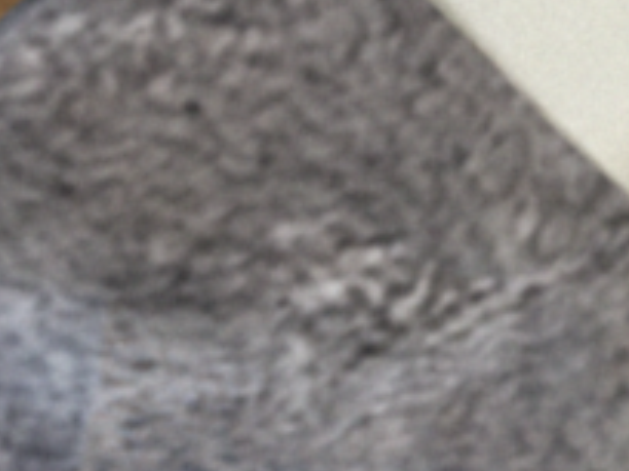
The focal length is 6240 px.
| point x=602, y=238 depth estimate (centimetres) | 47 |
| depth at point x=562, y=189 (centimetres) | 48 |
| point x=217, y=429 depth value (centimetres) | 48 |
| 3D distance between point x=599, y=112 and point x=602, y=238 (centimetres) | 4 |
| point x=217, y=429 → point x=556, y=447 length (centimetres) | 3 |
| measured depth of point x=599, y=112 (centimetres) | 43 |
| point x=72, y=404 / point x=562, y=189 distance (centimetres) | 4 |
